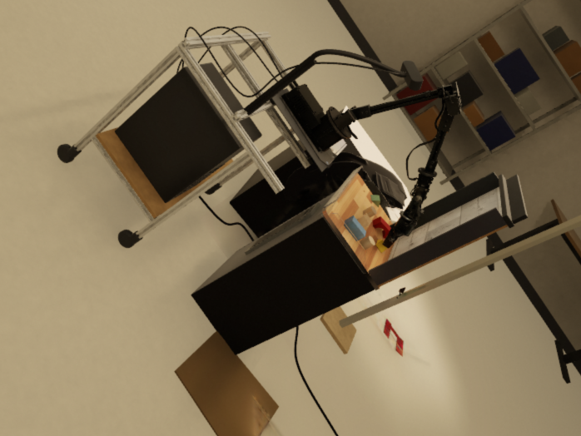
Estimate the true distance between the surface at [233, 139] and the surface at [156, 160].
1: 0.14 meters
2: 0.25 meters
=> 2: 0.25 meters
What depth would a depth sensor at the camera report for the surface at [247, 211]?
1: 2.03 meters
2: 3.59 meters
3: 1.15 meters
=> 1: 2.03 meters
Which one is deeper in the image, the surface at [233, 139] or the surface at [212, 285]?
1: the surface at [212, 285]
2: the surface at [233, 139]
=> 1: the surface at [212, 285]
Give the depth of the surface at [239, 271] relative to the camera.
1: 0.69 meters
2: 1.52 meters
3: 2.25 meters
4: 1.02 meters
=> 2: 1.52 meters
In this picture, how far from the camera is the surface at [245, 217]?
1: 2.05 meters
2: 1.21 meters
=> 1: 2.05 meters
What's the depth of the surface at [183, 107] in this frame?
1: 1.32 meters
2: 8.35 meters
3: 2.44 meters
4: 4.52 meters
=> 1: 1.32 meters
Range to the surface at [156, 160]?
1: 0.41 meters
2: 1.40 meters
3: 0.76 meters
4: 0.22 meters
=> 2: 1.40 meters
